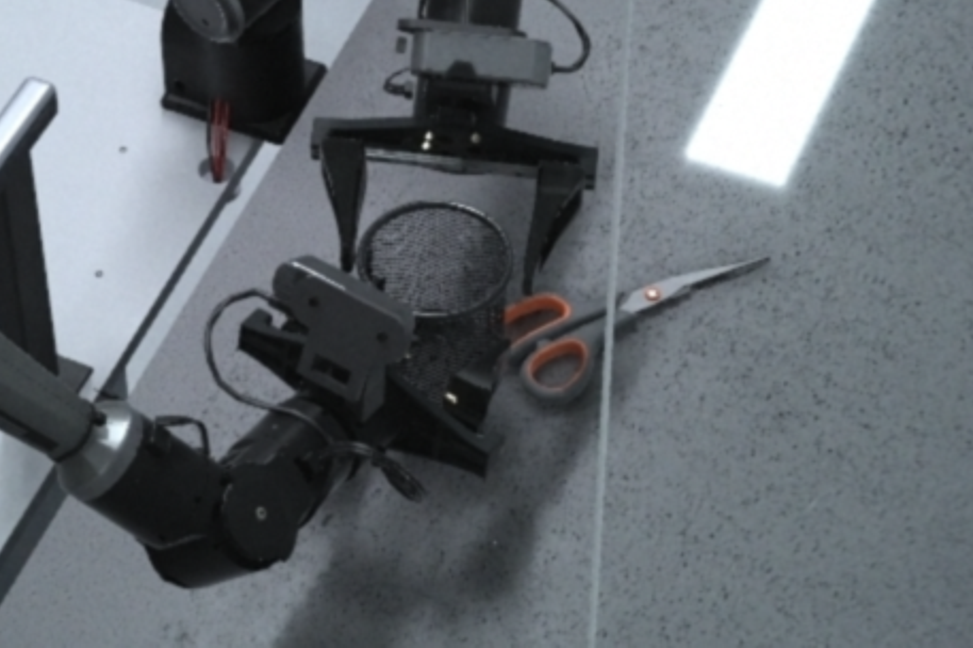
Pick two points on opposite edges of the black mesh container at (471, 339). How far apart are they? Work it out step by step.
Real span ≈ 10.0 cm
Edges: (369, 226), (497, 342)
Span in pixels = √((497 − 369)² + (342 − 226)²) = 173 px
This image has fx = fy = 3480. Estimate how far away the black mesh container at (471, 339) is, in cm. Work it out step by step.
Distance from the camera = focal length × real span ÷ span in pixels = 3480 × 10.0 ÷ 173 = 201.2 cm
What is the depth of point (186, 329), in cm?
216.2
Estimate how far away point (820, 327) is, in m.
2.151
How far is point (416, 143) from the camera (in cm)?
205.7
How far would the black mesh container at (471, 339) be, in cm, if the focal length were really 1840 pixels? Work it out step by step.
Distance from the camera = focal length × real span ÷ span in pixels = 1840 × 10.0 ÷ 173 = 106.4 cm
